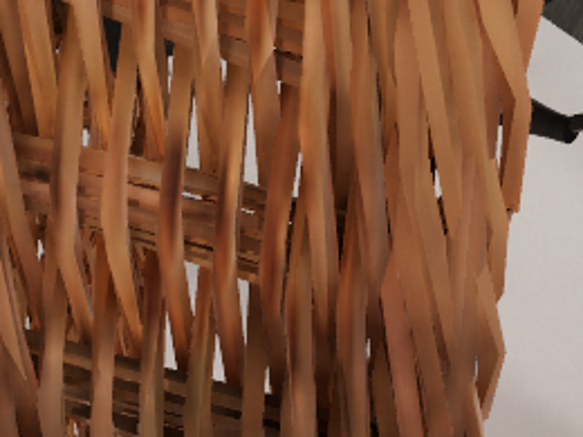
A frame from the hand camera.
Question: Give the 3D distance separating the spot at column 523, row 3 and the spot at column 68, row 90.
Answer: About 45 mm apart.

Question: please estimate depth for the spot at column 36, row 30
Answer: Looks like 101 mm.

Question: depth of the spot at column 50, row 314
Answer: Somewhere near 116 mm.

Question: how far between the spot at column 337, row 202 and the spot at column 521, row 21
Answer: About 29 mm, straight-line.

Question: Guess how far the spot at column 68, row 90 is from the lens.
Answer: It's about 105 mm away.

